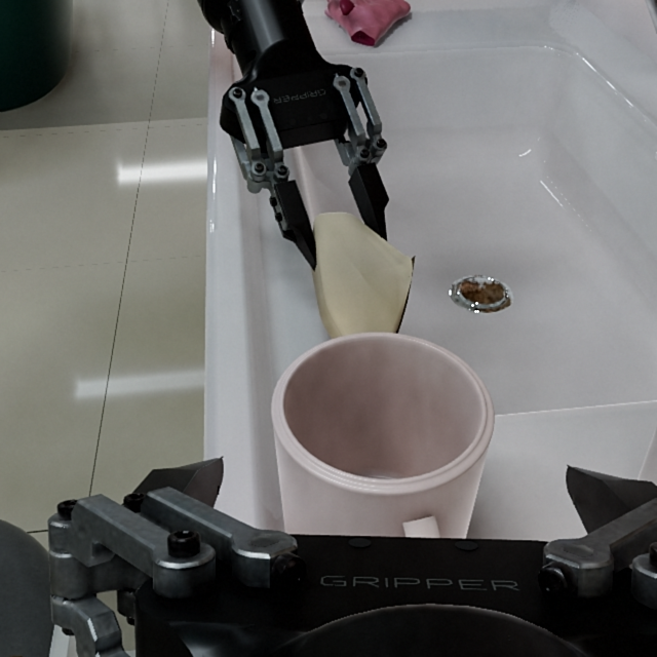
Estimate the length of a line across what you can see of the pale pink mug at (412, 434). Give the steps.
Real size ≈ 7.8 cm
Edges: (274, 431), (491, 437)
Apparent size = sqrt((491 - 274)^2 + (437 - 431)^2) = 217 px
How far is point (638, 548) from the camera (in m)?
0.130
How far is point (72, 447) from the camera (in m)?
1.393
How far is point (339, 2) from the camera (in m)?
0.854
